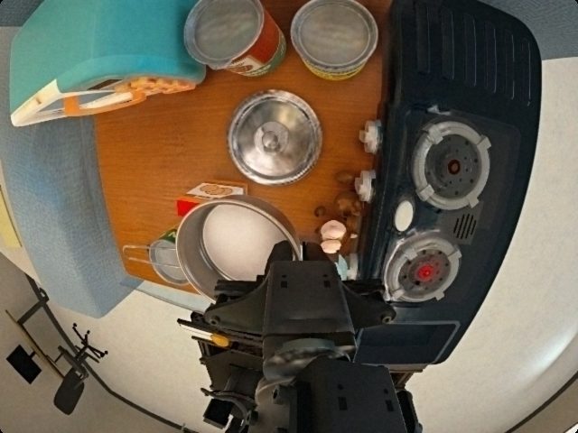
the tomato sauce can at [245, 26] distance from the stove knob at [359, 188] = 16.7cm
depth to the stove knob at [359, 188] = 22.0cm
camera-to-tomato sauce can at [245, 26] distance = 14.0cm
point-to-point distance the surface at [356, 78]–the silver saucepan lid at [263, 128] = 10.7cm
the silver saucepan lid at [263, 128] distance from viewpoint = 24.0cm
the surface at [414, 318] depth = 25.7cm
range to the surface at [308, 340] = 6.6cm
